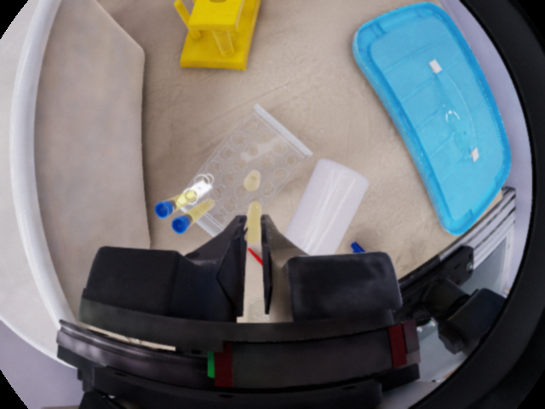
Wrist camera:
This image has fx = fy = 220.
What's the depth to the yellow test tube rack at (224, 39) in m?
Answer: 0.158 m
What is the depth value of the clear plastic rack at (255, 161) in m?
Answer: 0.205 m
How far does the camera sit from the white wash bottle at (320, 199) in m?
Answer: 0.197 m
